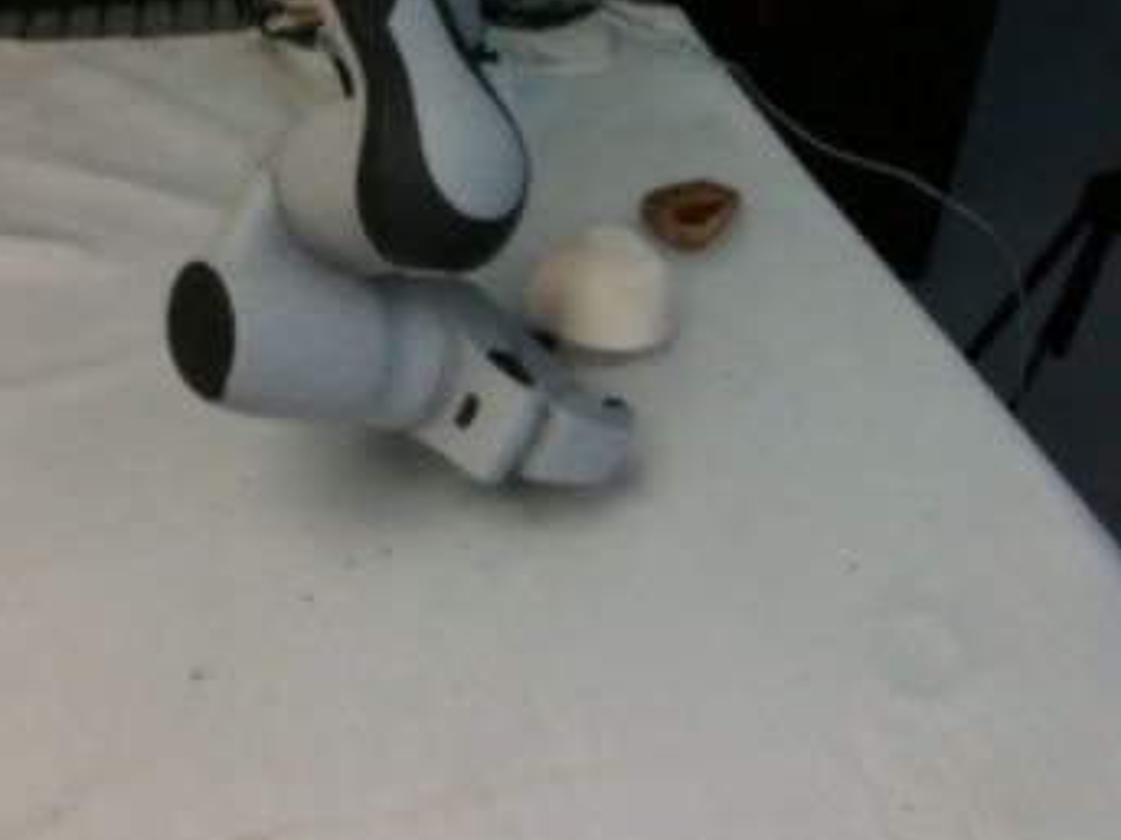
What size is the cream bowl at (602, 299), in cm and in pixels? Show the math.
Physical size: about 11.0 cm
Opposite edges: (527, 287), (672, 287)
Size in the image = 672 - 527 = 145 px
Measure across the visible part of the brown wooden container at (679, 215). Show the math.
Physical size: about 8.2 cm
Opposite edges: (640, 215), (735, 215)
Size in the image = 735 - 640 = 95 px
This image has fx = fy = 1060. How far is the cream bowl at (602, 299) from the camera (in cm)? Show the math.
Distance = focal length * physical size / size in the image = 1060 * 11.0 / 145 = 80.4 cm
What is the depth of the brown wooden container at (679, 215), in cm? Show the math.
Distance = focal length * physical size / size in the image = 1060 * 8.2 / 95 = 91.5 cm
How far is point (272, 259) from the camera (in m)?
0.550
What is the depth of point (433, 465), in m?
0.715
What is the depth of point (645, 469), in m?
0.719
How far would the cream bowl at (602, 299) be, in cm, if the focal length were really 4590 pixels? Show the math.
Distance = focal length * physical size / size in the image = 4590 * 11.0 / 145 = 348.2 cm
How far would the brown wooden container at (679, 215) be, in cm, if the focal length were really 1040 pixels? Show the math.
Distance = focal length * physical size / size in the image = 1040 * 8.2 / 95 = 89.8 cm
